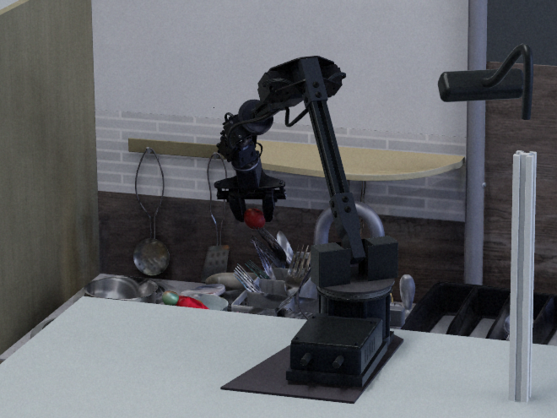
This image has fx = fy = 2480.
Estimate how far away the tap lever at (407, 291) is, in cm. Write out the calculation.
Actual span ≈ 5.3 cm
Edges: (407, 274), (407, 309)
Span in the image = 309 - 274 = 35 px
Depth = focal length · actual span / span in the image = 2480 · 5.3 / 35 = 375.5 cm
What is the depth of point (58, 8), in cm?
365.3
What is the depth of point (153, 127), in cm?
380.3
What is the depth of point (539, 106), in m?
3.606
